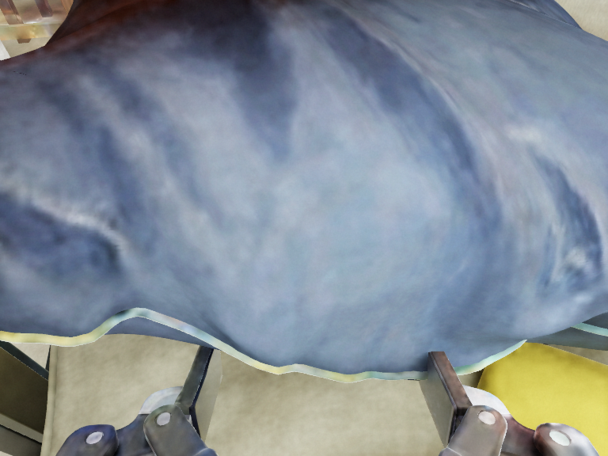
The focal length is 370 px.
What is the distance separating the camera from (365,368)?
0.474 feet

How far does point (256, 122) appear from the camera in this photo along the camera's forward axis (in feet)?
0.361

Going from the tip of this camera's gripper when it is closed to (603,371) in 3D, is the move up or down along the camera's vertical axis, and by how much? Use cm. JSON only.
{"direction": "down", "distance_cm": 2.3}

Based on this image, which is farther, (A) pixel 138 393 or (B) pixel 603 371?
(A) pixel 138 393

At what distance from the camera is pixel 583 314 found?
127 millimetres

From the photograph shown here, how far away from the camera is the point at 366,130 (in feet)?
0.365

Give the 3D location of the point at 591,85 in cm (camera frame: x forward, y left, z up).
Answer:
(13.5, -10.3, 5.1)

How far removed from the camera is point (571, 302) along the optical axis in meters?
0.130

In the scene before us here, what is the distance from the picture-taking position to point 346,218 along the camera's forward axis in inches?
4.30

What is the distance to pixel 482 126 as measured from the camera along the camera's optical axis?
115 millimetres

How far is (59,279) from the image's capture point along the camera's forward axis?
3.94 inches

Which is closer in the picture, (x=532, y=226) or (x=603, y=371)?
(x=532, y=226)

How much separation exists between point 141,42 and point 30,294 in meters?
0.083

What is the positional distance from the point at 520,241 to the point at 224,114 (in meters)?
0.099

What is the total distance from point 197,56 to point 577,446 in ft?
0.529

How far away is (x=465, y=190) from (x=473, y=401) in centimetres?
7.3

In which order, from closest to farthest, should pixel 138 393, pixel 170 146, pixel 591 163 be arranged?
pixel 170 146, pixel 591 163, pixel 138 393

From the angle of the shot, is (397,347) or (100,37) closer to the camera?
(100,37)

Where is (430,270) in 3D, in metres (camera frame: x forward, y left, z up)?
(0.120, -0.040, -0.014)

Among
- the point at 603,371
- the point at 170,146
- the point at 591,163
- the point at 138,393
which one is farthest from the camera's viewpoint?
the point at 138,393

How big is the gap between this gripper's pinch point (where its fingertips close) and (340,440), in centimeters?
7.0

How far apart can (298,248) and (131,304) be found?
0.054 meters

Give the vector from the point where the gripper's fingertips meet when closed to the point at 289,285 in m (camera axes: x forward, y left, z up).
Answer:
(-0.061, 0.011, 0.033)

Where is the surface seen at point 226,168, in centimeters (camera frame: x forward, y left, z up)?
(10.7, 2.2, 1.7)

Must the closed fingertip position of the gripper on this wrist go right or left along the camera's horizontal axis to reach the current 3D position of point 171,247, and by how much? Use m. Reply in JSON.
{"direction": "left", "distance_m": 0.044}

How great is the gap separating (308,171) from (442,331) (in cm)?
8.3

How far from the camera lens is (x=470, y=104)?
0.119 meters
